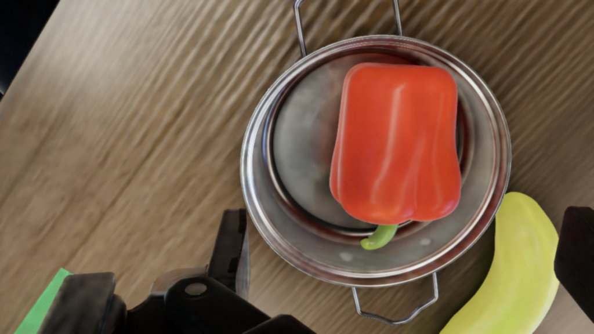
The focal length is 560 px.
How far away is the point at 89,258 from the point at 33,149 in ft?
0.180

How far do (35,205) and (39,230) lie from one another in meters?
0.012

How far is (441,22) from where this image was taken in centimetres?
21.7

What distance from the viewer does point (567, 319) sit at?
10.49 inches

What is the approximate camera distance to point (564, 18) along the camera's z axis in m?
0.216

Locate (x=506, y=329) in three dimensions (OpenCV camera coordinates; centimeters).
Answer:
(8.7, 6.7, 23.2)

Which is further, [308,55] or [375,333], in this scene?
[375,333]

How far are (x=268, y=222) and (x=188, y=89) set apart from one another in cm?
6.3

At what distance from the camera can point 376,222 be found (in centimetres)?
19.7

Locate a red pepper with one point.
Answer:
(410,177)

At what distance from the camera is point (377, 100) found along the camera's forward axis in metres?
0.190

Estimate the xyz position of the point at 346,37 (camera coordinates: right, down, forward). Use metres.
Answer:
(0.019, -0.051, 0.219)

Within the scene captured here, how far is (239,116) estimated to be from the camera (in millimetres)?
230

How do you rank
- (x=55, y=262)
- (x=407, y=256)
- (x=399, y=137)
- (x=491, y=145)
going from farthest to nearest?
1. (x=55, y=262)
2. (x=407, y=256)
3. (x=491, y=145)
4. (x=399, y=137)

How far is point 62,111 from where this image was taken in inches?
9.01

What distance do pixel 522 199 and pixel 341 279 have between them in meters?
0.082

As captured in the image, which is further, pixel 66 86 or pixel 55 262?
pixel 55 262

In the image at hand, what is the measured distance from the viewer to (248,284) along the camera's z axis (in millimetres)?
151
